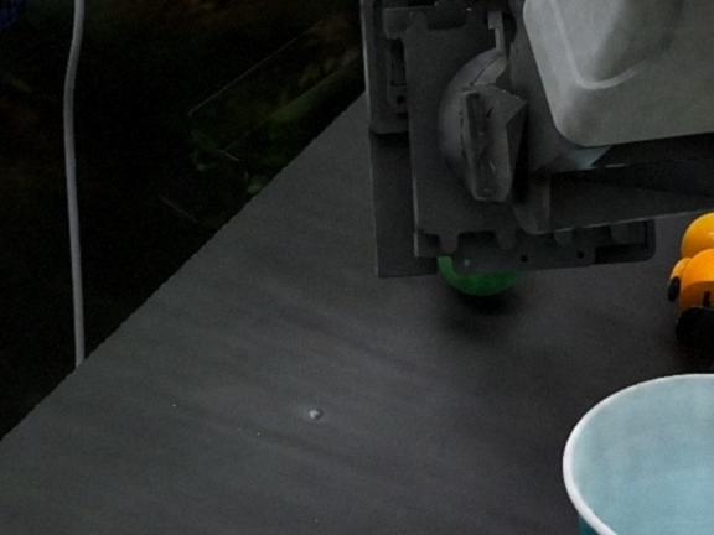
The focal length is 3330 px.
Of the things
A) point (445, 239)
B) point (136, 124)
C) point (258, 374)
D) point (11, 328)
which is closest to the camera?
point (445, 239)

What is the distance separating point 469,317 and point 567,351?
0.042 m

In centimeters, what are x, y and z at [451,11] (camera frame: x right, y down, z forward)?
(3.3, -8.9, 115.3)

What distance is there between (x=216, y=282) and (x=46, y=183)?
4.363 ft

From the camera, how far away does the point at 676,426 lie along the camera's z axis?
1.057 meters

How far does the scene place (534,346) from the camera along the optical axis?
1.256m

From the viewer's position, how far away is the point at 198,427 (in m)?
1.213

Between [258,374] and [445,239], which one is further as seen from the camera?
[258,374]

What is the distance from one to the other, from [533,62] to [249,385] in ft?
0.984

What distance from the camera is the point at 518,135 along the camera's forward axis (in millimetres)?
979

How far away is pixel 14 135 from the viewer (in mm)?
2652

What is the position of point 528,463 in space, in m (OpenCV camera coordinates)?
(0.062, 0.071, 1.200)

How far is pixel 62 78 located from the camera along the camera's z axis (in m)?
2.718

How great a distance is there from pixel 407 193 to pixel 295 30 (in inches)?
63.84

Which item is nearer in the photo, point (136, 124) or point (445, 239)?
point (445, 239)

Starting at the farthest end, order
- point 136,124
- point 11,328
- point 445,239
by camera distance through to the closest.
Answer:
point 136,124 → point 11,328 → point 445,239

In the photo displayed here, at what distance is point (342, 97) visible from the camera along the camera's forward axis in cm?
270.4

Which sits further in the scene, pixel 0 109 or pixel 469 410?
pixel 0 109

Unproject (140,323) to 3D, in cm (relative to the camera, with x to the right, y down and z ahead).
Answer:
(-8.2, 2.1, 126.3)

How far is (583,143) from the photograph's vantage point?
0.950m

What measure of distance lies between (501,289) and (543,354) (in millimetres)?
34

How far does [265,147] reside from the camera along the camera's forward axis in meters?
2.644

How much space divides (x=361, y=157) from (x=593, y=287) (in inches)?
4.92
